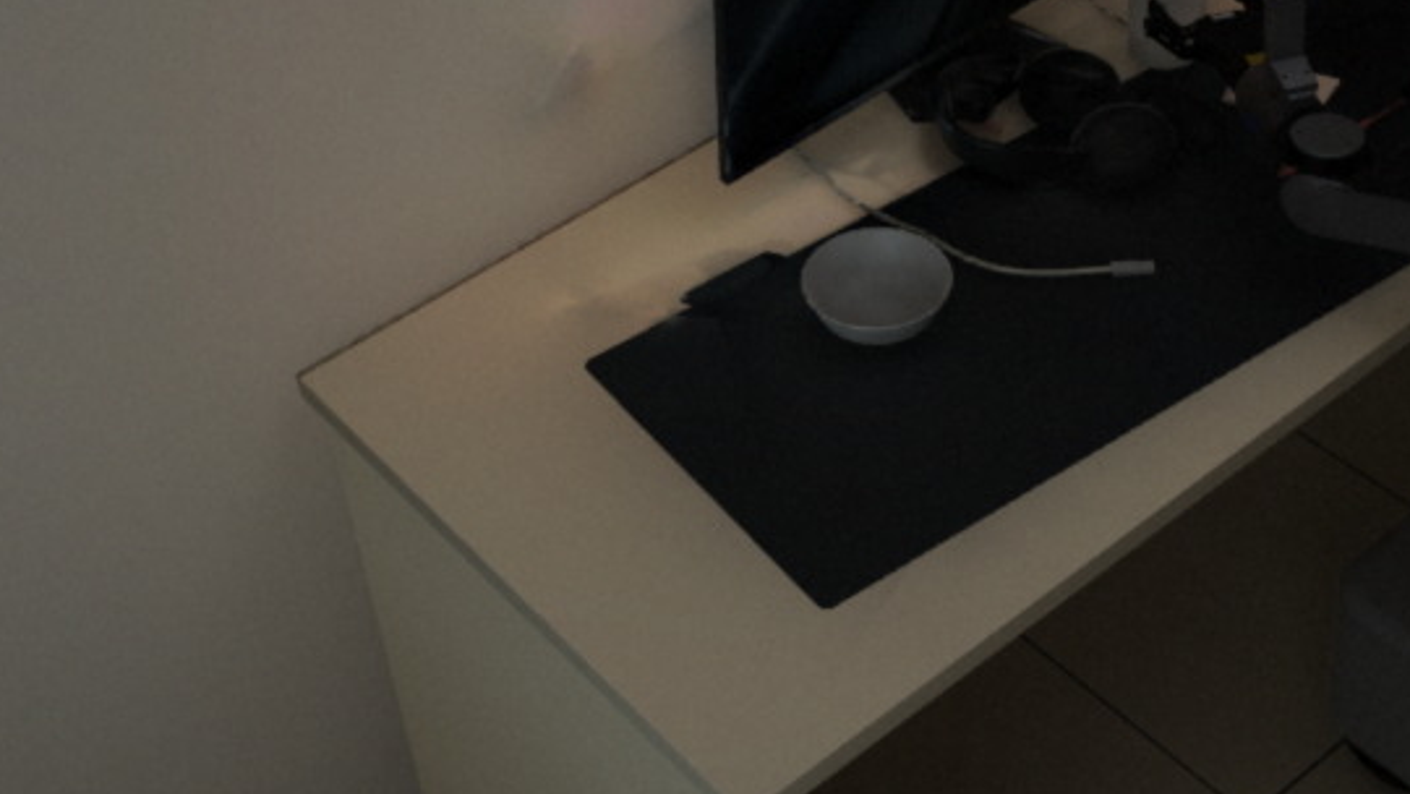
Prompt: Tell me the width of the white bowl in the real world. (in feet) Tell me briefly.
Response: 0.4 feet wide.

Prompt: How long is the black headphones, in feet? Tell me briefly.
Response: Looks like 0.7 feet.

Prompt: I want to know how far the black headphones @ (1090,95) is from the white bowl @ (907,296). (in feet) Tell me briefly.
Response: Estimated: 0.9 feet.

